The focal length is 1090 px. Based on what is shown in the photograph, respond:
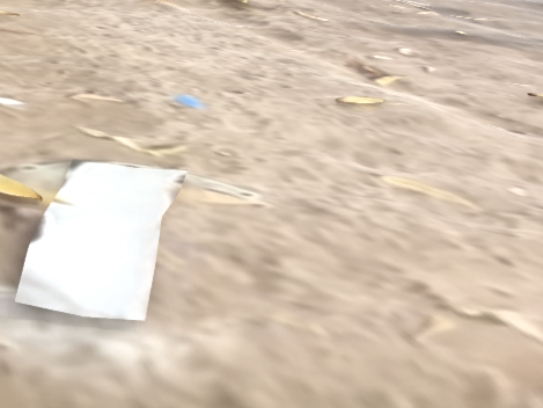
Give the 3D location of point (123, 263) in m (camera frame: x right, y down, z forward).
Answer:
(-0.055, 0.022, 0.403)

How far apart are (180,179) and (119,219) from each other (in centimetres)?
6.4

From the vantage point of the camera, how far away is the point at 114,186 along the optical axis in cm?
48.5

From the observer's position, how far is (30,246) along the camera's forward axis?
403 millimetres

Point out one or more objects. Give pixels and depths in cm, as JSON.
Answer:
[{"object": "dry yellow leaf", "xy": [7, 187], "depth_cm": 46.3}, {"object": "white paper scrap", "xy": [61, 268], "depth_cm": 39.0}]

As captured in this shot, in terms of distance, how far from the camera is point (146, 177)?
0.503 m

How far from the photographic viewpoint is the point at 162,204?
469 mm

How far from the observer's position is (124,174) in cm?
50.3

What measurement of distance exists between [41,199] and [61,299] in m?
0.098

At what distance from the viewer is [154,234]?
0.434 metres

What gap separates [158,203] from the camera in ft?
1.543

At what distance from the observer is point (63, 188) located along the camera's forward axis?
468 millimetres

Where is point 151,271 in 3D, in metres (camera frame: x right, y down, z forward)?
(-0.044, 0.025, 0.398)
